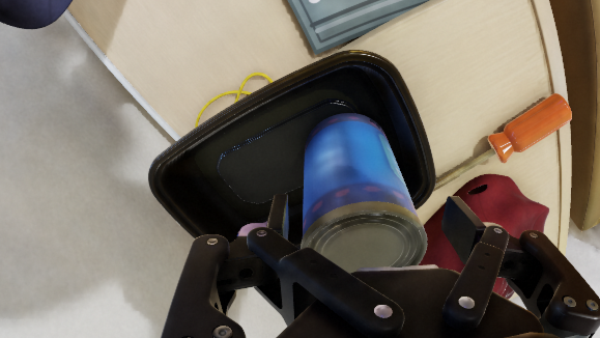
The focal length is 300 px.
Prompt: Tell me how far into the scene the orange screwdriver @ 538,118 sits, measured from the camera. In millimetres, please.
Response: 220 mm

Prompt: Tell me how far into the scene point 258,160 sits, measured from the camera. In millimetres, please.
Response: 260 mm

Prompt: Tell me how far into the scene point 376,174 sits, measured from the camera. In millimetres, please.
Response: 173 mm

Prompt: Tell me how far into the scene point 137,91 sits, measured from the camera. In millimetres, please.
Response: 248 mm

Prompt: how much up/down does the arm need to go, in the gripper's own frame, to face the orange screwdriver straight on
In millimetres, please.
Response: up 43 mm

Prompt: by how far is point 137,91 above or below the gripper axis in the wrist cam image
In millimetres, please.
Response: up 63 mm

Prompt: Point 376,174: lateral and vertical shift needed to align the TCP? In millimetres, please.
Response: right 7 mm / up 13 mm

